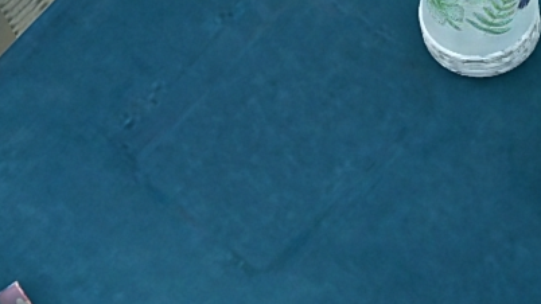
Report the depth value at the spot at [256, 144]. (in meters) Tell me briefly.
1.26 meters from the camera.

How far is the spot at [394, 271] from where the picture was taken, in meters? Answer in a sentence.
I'd say 1.20 meters.

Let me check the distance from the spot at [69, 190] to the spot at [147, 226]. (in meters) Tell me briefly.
About 0.06 meters.

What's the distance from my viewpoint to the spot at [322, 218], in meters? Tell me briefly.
About 1.23 meters from the camera.

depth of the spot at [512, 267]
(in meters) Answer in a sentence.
The spot at [512, 267] sits about 1.19 meters away.

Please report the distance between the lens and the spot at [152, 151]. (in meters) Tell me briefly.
Depth: 1.27 meters.

